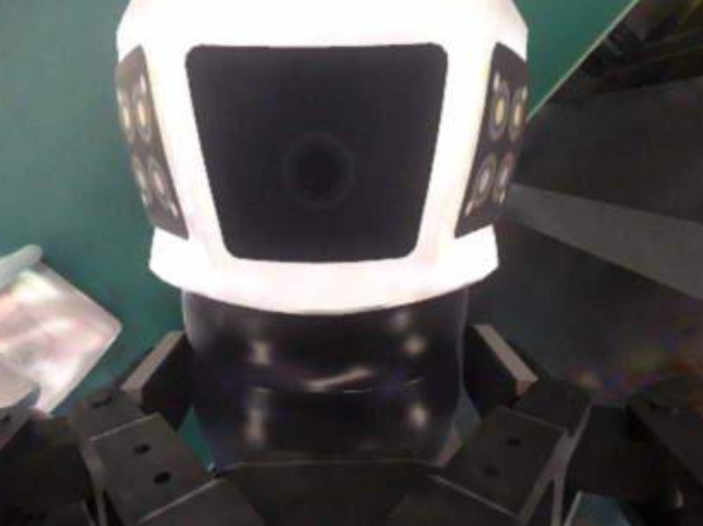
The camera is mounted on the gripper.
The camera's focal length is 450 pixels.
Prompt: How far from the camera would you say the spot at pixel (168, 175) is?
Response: approximately 9.1 cm

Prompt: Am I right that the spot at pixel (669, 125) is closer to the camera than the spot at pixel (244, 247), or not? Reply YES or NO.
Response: NO

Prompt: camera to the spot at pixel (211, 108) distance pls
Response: approximately 7.4 cm

